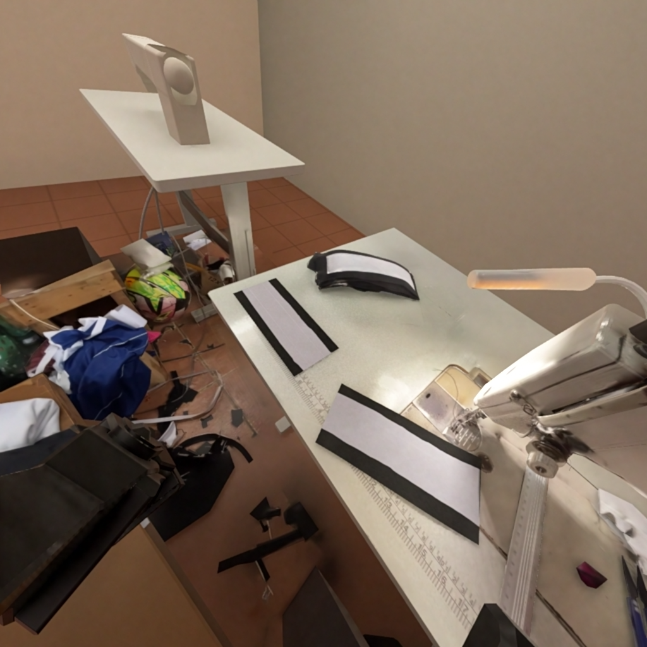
1. In terms of distance from the camera, by what margin does the white cloth at (14, 431) exceed the point at (553, 476)?
Approx. 22.0 centimeters
2. In terms of distance from the camera, by what margin does the point at (497, 465) exceed the sewing machine at (596, 396)?
Approx. 13.4 centimeters
3. In terms of distance from the camera, by what margin does the point at (637, 429) exceed the point at (39, 479)?
Approx. 6.5 centimeters
4. In terms of distance from the camera, by what margin does the point at (492, 479) exceed the point at (67, 574)?
Approx. 18.8 centimeters
5. Range to the point at (193, 512)?
Approx. 76.0 centimeters
6. What's the spatial distance between the sewing machine at (596, 396) and the point at (39, 479)?
Approx. 34.2 centimeters
7. I'd like to know the distance between the point at (193, 512) and the white cloth at (14, 431).
Approx. 57.6 centimeters
